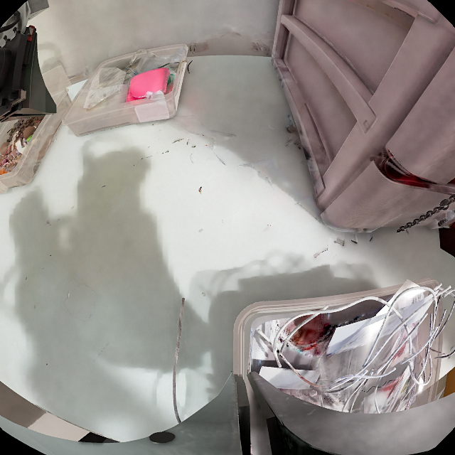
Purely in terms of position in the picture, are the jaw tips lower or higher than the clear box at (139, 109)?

Lower.

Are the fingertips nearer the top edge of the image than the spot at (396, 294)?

No.

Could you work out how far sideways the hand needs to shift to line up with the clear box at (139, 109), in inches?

3.6 in to the left.

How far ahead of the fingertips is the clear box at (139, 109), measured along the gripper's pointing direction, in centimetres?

About 12.4 cm.

